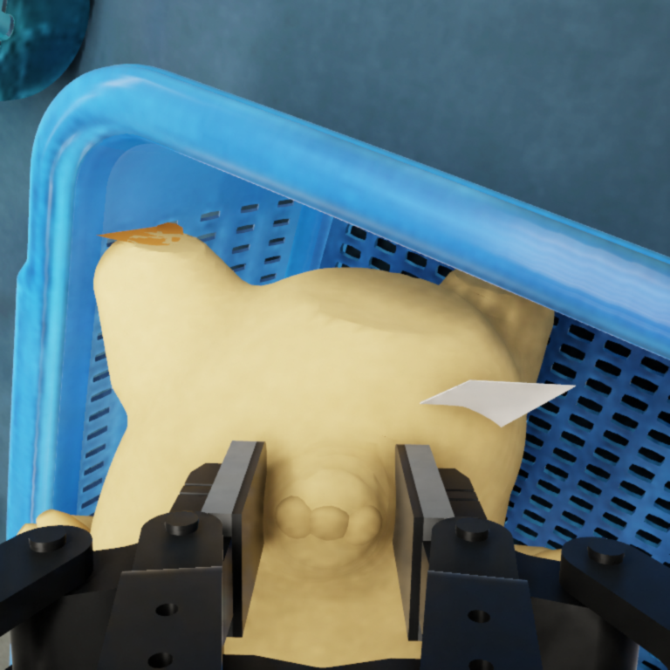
The blue basket at column 141, row 166 appears at a camera distance of 0.200 m.
The spot at column 550, row 10 appears at a camera distance of 0.223 m.
The spot at column 150, row 390 appears at a camera distance of 0.190 m.
The spot at column 169, row 252 appears at a camera distance of 0.195 m.
The spot at column 231, row 154 appears at a camera distance of 0.161 m.
The spot at column 651, row 228 appears at a camera distance of 0.231 m.
A string stretched from the spot at column 276, row 0 to the blue basket at column 141, row 166 would measure 0.097 m.
The distance from the spot at column 651, row 228 to the spot at column 169, row 252 is 0.142 m.
